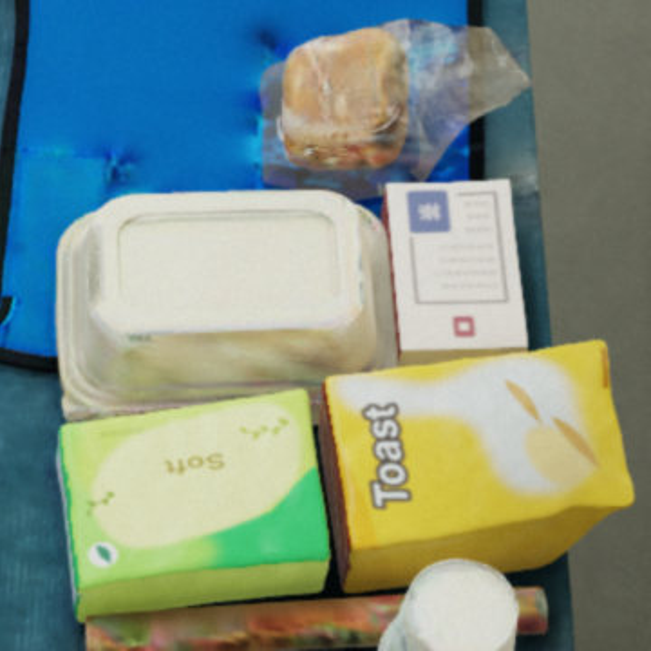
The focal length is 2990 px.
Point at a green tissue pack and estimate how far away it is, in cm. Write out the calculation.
Pixel: (178, 509)
Opposite edges: (65, 521), (321, 489)
Apparent size = sqrt((321 - 65)^2 + (521 - 489)^2) = 258 px
Physical size: about 13.4 cm
Depth = focal length * physical size / apparent size = 2990 * 13.4 / 258 = 155.3 cm
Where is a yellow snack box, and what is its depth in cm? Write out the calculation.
Pixel: (436, 452)
Opposite edges: (325, 487), (621, 446)
Apparent size = sqrt((621 - 325)^2 + (487 - 446)^2) = 299 px
Physical size: about 15.6 cm
Depth = focal length * physical size / apparent size = 2990 * 15.6 / 299 = 156.0 cm
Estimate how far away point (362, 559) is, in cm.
155.5
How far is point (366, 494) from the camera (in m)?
1.555
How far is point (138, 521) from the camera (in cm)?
154.7
